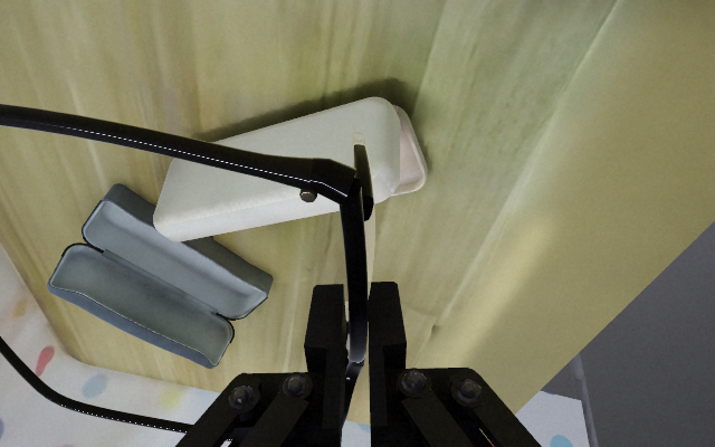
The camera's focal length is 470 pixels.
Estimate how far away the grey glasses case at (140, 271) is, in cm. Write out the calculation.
Actual size: about 15.3 cm
Edges: (82, 236), (233, 327)
Size in pixels = sqrt((233 - 82)^2 + (327 - 236)^2) = 176 px
Depth = focal length * actual size / size in pixels = 470 * 15.3 / 176 = 40.9 cm
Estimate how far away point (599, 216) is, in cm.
33.1
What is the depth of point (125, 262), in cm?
40.6
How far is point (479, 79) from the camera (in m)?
0.272
